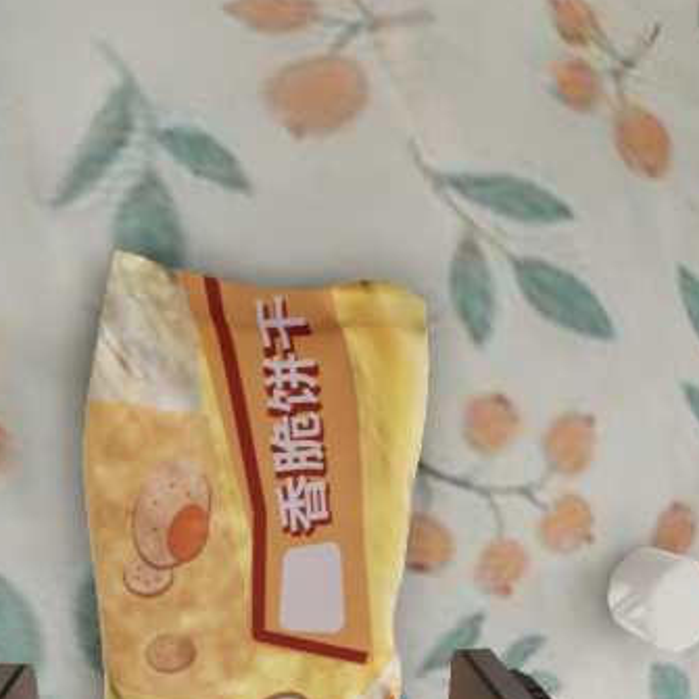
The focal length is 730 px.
1. How far does the yellow snack packet near <236, 589> lie from the point of view of this shot (centimetres)? Leave out the unit.
17.8
2. Assess if the spot at <560, 153> is at a larger distance from the camera than the spot at <222, 410>.
Yep
3. Looking at this photo, what's the depth of the spot at <207, 305> (centimetres)? Leave out the unit.
18.7
